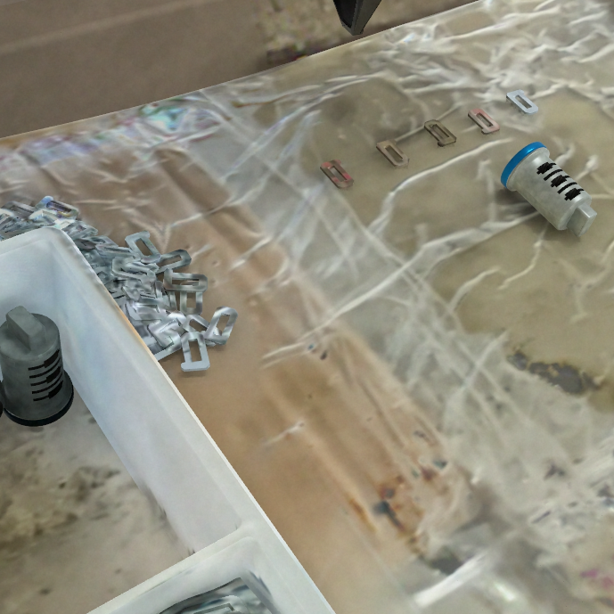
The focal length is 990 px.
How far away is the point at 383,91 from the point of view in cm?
32.8

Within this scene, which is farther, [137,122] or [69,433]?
[137,122]

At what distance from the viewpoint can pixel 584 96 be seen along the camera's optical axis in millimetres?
339

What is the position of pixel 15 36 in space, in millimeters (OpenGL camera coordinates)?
(-460, 428, -1560)

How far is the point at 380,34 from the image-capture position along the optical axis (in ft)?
1.147

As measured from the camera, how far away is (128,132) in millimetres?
300

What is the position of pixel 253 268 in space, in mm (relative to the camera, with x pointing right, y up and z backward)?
(-15, 10, -270)

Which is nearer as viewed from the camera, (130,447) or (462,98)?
(130,447)

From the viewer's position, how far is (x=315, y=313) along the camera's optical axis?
10.32 inches

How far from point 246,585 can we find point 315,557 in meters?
0.040

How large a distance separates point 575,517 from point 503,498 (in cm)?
1.7

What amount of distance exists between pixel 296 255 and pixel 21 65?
1423 mm

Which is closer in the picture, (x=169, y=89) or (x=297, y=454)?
(x=297, y=454)

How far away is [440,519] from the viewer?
22.7cm

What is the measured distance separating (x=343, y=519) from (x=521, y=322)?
0.080 metres

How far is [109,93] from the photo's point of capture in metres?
1.692

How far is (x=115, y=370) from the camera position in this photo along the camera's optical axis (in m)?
0.205
